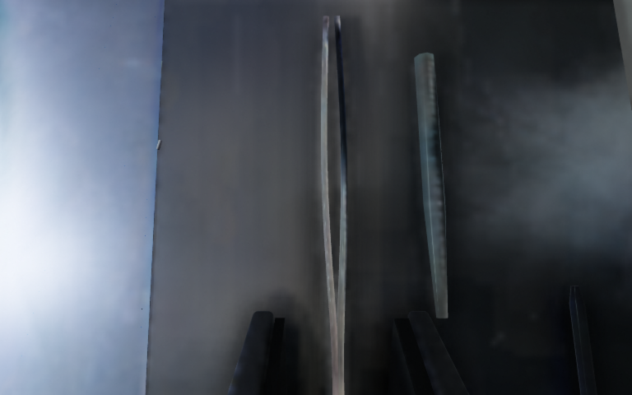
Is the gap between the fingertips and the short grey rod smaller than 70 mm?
yes
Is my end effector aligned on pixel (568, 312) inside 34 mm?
no
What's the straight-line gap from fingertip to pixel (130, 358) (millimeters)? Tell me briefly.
About 50 mm.
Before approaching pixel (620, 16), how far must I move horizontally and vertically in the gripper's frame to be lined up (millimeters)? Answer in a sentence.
Move the gripper 84 mm right and 74 mm up.
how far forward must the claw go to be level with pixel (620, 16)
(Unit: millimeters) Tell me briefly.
Around 61 mm to go.
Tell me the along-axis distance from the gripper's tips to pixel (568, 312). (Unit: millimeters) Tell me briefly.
Estimated 14 mm.
